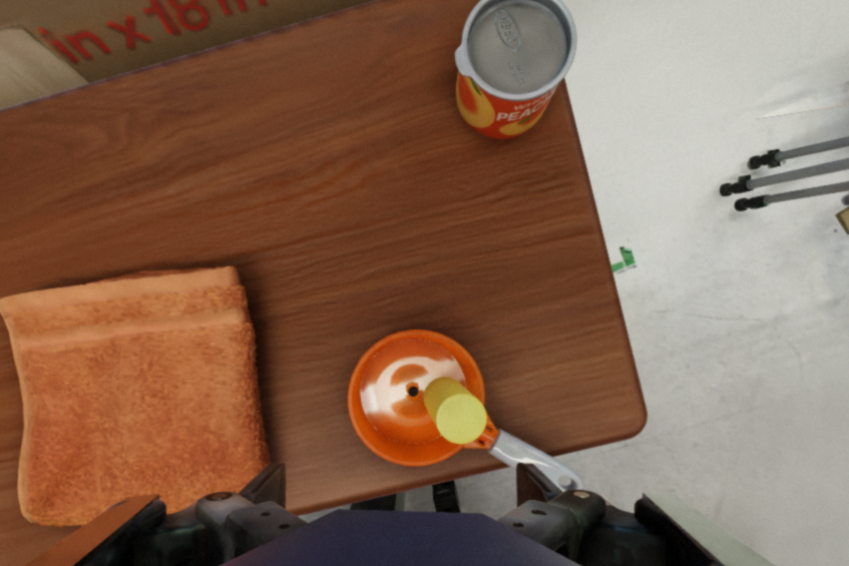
- side shift to align with the surface at <170, 43>: 7 in left
- the yellow block position wrt fingertips: 1 in right; 0 in up; 3 in forward
- up-down alignment to the surface at <170, 43>, tool frame: 11 in up
